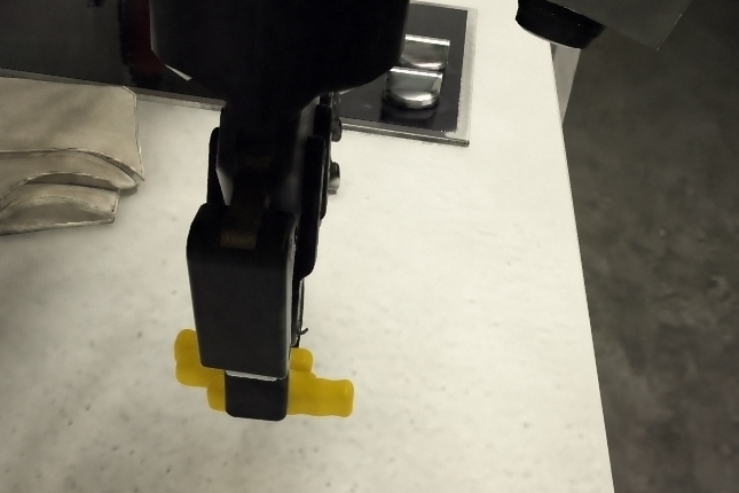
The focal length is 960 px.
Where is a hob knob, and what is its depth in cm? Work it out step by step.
Location: (399, 81)
Edges: (384, 85), (439, 91)
Span in pixels = √((439 − 384)² + (91 − 85)²) = 55 px
Actual span ≈ 4.2 cm
Depth = focal length × actual span / span in pixels = 960 × 4.2 / 55 = 73.3 cm
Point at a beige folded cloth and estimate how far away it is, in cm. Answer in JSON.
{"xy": [32, 134], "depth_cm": 59.4}
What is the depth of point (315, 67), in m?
0.252
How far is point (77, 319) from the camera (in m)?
0.477
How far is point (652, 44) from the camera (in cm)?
21.5
